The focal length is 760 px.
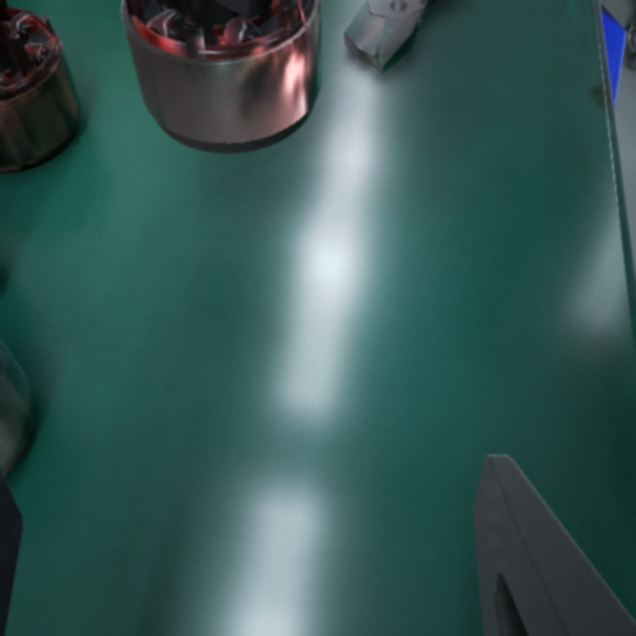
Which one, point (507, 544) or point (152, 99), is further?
point (152, 99)

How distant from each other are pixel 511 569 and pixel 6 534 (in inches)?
2.73

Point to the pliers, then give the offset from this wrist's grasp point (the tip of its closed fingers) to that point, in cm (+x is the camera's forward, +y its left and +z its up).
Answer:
[388, 42], offset (17.6, -3.7, 12.7)

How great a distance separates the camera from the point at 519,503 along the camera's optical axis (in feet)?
0.299

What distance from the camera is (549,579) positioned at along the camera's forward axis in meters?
0.079

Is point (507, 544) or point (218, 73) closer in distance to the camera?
point (507, 544)

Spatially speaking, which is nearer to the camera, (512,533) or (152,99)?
(512,533)

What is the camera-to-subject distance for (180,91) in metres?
0.182

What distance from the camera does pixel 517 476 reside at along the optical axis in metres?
0.097

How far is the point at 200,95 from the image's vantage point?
7.13 inches

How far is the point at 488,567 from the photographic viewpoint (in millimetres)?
101

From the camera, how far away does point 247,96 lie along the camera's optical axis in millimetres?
182

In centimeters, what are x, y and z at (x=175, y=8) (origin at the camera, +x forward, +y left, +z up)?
(19.5, 3.7, 8.0)

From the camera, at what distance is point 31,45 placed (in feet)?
0.795

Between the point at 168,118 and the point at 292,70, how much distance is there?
3.5cm

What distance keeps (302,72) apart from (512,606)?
0.136m

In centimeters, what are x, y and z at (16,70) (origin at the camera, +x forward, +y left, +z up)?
(26.9, 10.7, 8.8)

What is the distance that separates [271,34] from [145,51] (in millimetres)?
30
